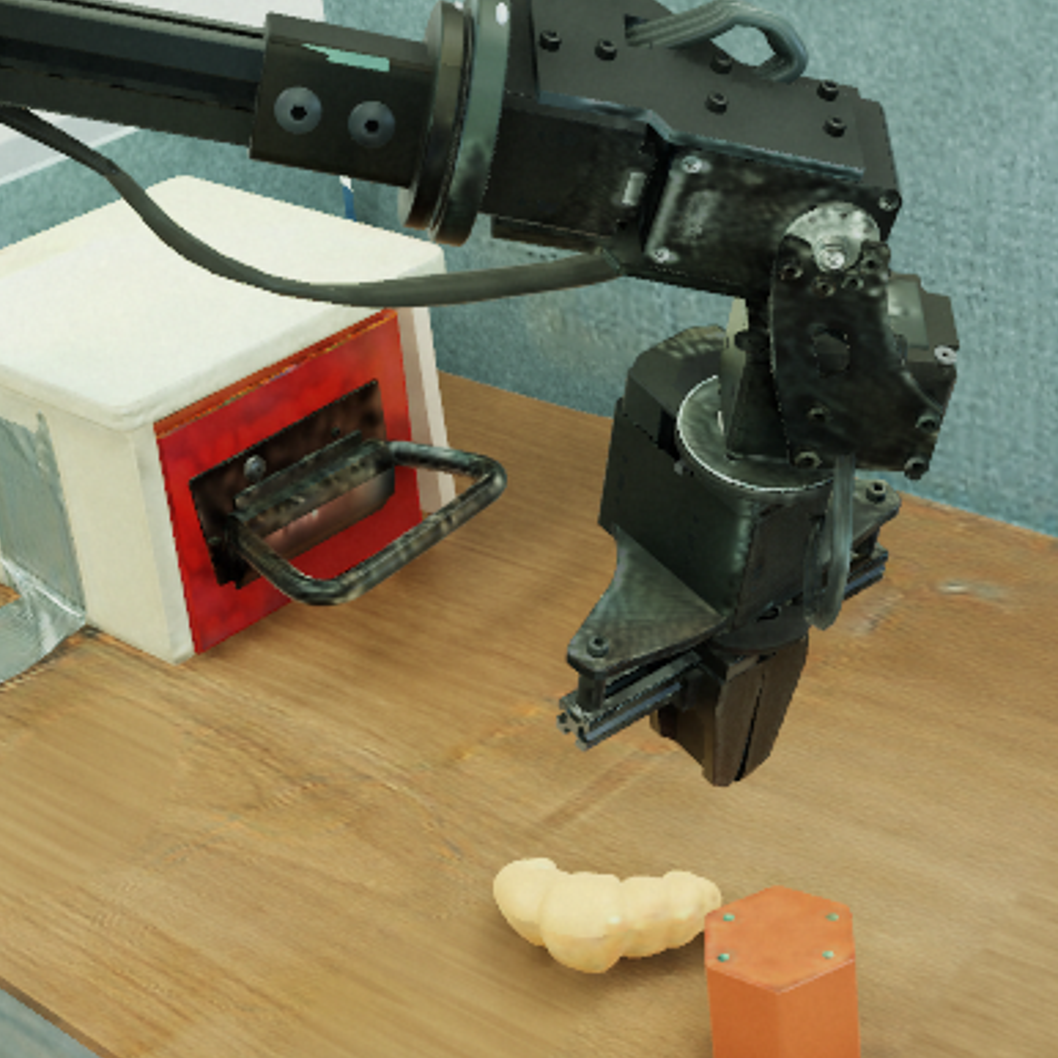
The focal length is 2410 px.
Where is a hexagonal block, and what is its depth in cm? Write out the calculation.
Location: (790, 996)
Edges: (710, 1001), (857, 990)
Span in the image = √((857 − 710)² + (1001 − 990)²) = 147 px
Real span ≈ 3.8 cm
Depth = focal length × real span / span in the image = 2410 × 3.8 / 147 = 62.3 cm
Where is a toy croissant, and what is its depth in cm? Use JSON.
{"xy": [596, 908], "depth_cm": 66.3}
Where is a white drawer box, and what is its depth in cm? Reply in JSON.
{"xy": [31, 445], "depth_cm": 84.3}
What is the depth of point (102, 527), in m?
0.83
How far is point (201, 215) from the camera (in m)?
0.92
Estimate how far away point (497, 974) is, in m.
0.69
